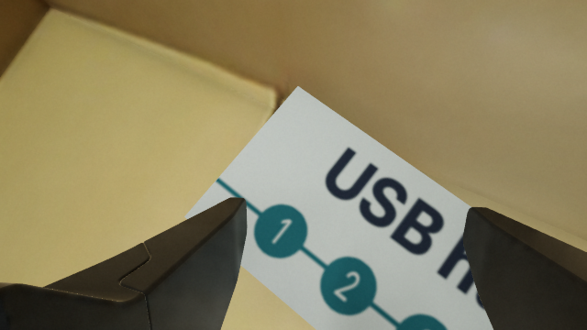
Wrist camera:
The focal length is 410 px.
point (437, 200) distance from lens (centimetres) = 15.1
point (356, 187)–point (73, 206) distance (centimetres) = 15.2
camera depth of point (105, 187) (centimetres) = 21.8
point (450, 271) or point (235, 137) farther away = point (235, 137)
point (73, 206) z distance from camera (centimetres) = 21.6
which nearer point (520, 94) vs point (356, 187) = point (520, 94)
